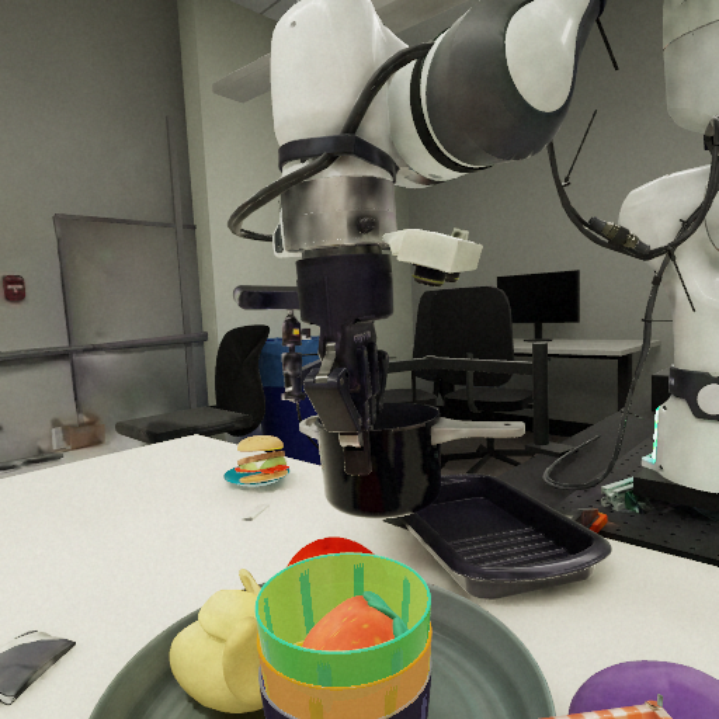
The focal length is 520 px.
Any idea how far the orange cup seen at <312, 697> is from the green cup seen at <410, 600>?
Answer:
0.069 m
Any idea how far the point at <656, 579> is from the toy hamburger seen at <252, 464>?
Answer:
0.484 m
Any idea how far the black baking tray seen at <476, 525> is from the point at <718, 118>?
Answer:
0.489 m
